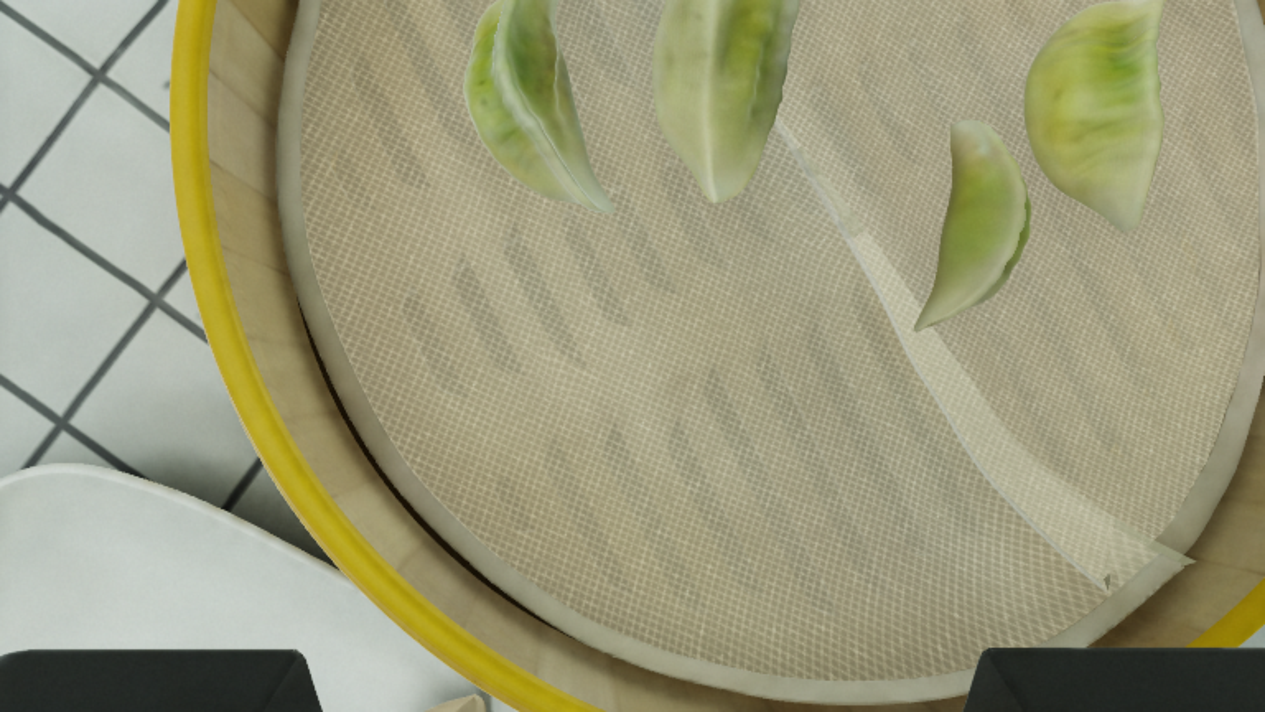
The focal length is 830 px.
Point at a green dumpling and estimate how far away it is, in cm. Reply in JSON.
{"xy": [705, 70], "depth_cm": 17.9}
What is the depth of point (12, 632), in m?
0.20
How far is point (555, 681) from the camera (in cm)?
15.9
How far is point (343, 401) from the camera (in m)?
0.19
